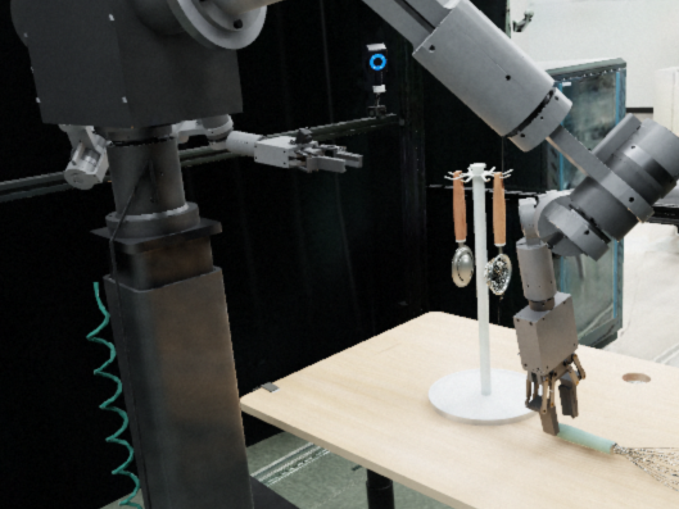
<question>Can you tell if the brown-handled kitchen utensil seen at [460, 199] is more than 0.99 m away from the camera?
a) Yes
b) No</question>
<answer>a) Yes</answer>
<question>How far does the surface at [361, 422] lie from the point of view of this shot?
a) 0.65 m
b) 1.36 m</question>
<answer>b) 1.36 m</answer>
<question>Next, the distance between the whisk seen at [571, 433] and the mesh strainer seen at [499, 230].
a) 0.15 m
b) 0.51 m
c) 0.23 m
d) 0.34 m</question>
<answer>d) 0.34 m</answer>
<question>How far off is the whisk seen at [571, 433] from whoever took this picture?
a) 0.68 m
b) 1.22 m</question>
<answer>b) 1.22 m</answer>
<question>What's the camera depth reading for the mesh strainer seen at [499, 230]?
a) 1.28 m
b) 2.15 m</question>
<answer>a) 1.28 m</answer>
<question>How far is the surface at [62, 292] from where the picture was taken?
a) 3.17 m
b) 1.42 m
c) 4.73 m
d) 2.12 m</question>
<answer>d) 2.12 m</answer>
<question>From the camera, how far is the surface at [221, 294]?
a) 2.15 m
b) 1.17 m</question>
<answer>b) 1.17 m</answer>
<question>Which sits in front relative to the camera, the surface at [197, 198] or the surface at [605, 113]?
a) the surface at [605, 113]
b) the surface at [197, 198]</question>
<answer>b) the surface at [197, 198]</answer>
